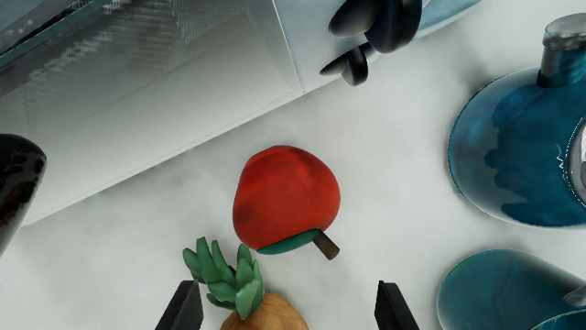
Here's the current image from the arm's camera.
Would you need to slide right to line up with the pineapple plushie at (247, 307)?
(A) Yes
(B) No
B

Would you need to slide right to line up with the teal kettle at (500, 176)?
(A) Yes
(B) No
A

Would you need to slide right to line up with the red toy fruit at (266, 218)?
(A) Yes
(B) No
B

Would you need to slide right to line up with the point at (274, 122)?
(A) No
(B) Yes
A

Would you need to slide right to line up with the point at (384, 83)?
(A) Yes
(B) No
A

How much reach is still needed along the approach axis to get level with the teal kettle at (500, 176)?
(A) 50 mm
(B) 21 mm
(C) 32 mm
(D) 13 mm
A

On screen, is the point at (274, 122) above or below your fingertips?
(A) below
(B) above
B

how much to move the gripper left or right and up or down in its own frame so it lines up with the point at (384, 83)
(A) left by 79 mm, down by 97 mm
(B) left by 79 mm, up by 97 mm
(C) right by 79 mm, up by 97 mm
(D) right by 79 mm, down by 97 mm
C

